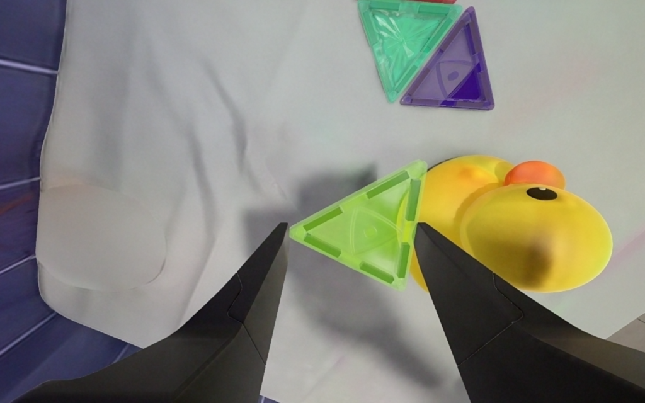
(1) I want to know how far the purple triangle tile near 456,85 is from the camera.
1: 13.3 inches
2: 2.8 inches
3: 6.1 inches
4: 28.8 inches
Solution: 3
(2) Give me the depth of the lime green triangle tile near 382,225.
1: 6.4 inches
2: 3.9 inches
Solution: 2
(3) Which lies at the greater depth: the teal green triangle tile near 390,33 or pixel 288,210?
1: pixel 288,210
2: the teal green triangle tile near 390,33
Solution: 1
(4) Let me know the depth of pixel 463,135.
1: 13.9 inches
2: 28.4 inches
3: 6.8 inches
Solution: 3
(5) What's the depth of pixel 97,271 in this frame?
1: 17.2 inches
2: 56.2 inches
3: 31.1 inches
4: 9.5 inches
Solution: 4
